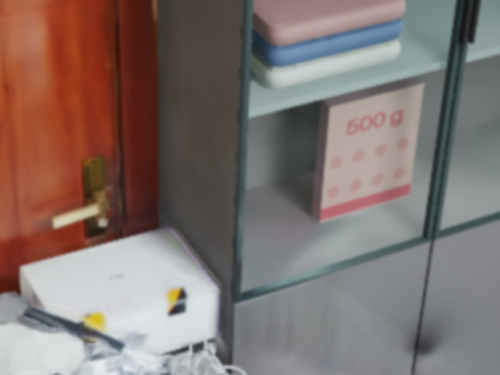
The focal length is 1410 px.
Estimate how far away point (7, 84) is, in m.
2.65
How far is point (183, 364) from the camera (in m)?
2.79
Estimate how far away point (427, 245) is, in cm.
301.8
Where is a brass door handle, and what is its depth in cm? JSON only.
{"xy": [93, 167], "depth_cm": 286.2}
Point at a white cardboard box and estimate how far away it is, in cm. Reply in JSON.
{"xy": [133, 284], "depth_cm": 283.5}
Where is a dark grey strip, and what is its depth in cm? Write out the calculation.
Pixel: (45, 318)
Endpoints: (24, 310), (124, 344)
Span in the image = sqrt((124 - 24)^2 + (344 - 310)^2) = 106 px
Physical span ≈ 20.7 cm
Distance = focal length * physical span / span in the image = 1410 * 20.7 / 106 = 275.3 cm
